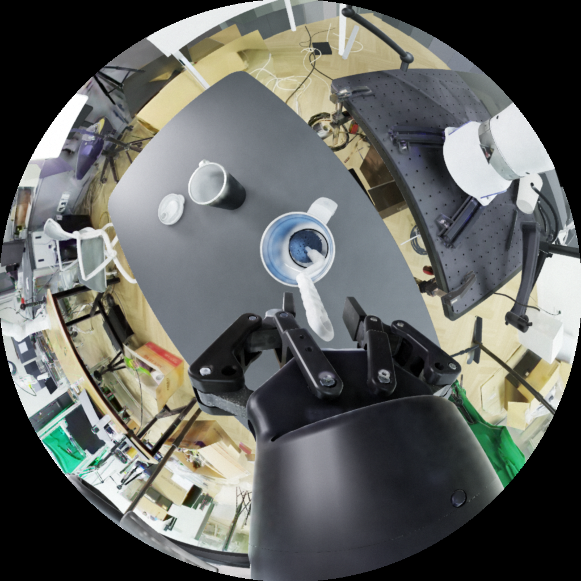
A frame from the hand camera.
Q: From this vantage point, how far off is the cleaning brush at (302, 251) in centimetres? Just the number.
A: 35.0
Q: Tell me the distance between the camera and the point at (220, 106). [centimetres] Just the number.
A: 37.8
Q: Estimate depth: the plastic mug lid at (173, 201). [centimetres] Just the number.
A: 44.4
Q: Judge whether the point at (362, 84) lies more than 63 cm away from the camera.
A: nope
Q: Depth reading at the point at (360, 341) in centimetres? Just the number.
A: 13.0
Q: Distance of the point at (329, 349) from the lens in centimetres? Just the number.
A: 9.9
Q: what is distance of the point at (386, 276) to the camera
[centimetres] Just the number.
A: 42.2
